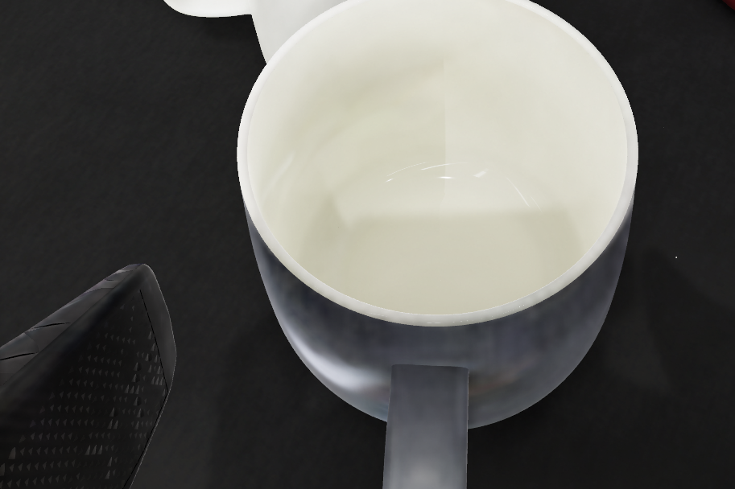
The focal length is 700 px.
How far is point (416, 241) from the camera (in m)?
0.218
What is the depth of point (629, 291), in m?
0.214
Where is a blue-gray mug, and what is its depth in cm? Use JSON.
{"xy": [461, 200], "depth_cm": 22.4}
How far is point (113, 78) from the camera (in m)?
0.262
